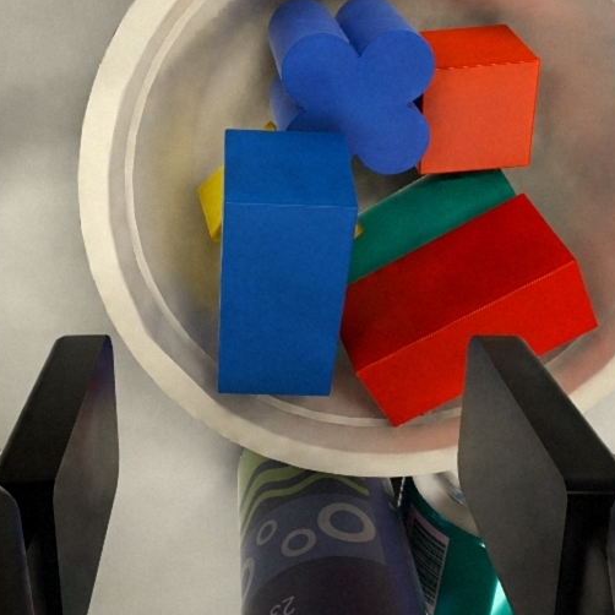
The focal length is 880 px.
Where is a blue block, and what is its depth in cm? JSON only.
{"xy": [294, 241], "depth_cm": 19.2}
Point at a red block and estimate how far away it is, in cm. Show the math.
Position in the image: (424, 298)
Endpoints: (351, 364), (572, 253)
Span in the image = √((572 − 351)² + (364 − 253)²) = 247 px
True span ≈ 5.9 cm
Depth = focal length × true span / span in the image = 880 × 5.9 / 247 = 21.0 cm
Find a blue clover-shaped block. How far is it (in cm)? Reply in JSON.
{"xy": [322, 69], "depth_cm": 20.5}
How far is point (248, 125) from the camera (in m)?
0.258
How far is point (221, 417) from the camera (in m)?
0.229
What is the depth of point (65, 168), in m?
0.267
